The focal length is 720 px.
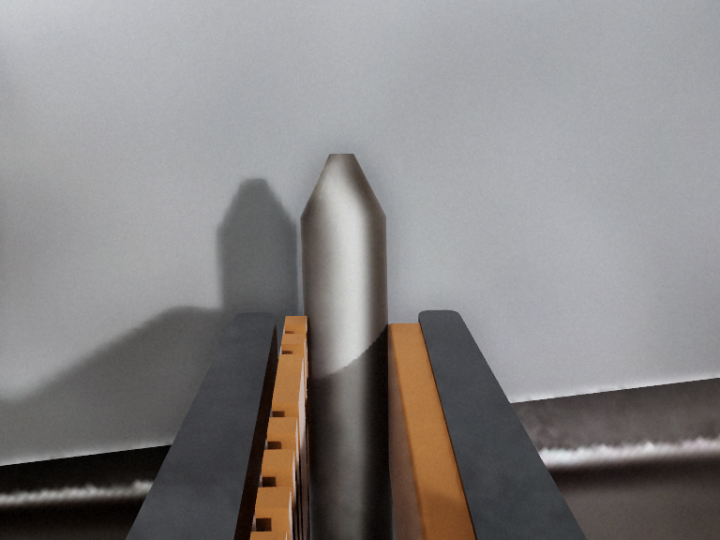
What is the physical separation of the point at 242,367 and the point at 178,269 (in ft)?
0.103

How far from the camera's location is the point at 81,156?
0.086 metres

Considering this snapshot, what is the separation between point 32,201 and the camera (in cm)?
8.7

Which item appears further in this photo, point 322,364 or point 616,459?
point 616,459

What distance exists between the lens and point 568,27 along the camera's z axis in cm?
8.7

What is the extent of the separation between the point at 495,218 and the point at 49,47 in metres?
0.057

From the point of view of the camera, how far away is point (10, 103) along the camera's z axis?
0.281 ft

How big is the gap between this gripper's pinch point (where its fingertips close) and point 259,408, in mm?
19

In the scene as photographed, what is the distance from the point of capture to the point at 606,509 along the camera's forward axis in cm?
10.8

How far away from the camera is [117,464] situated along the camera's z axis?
0.346 ft

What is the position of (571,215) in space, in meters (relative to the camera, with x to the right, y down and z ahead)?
(0.026, -0.007, 0.089)

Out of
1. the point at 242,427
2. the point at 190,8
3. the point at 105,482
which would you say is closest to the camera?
the point at 242,427

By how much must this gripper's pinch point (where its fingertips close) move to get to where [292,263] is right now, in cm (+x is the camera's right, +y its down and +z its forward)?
(-0.7, -1.2, 1.5)

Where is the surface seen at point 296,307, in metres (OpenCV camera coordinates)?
(-0.008, 0.005, 0.089)

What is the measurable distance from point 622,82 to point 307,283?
0.157ft

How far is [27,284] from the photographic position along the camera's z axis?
88 millimetres

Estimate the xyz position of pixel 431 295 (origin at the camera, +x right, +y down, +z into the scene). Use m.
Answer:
(0.009, 0.003, 0.089)

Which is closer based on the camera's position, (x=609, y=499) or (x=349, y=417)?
(x=349, y=417)

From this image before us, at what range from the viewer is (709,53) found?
0.088 meters

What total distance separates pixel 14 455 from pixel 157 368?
0.068 feet

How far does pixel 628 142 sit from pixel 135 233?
6.1 centimetres

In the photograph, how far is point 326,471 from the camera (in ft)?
0.227

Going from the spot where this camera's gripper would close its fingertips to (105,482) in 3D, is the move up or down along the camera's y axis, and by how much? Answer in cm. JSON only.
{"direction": "down", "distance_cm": 1.9}

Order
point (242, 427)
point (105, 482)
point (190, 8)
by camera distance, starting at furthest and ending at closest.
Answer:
point (105, 482) > point (190, 8) > point (242, 427)

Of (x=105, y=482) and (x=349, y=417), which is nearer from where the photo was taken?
(x=349, y=417)

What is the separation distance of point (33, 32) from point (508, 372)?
70 millimetres

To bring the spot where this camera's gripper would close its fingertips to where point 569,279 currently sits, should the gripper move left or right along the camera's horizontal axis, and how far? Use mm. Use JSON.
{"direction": "right", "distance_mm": 27}
